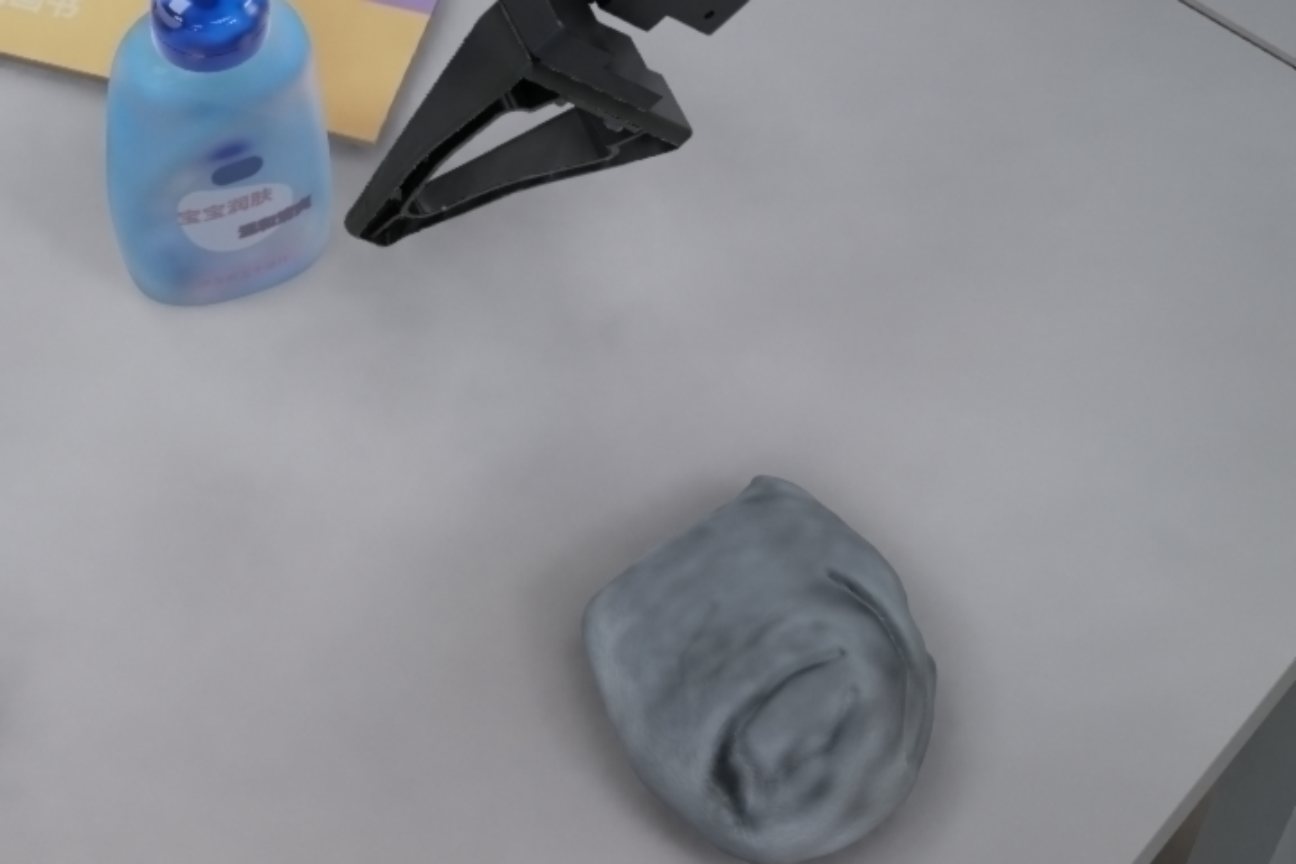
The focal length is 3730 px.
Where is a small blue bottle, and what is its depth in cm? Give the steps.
Pixel: (213, 233)
Opposite edges: (106, 164), (329, 144)
Span in pixels = √((329 - 106)² + (164 - 144)²) = 224 px
Actual span ≈ 5.4 cm
Distance = focal length × actual span / span in pixels = 3730 × 5.4 / 224 = 89.9 cm
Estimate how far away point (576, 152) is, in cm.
85.2
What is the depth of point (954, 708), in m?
0.870
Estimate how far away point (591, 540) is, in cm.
89.4
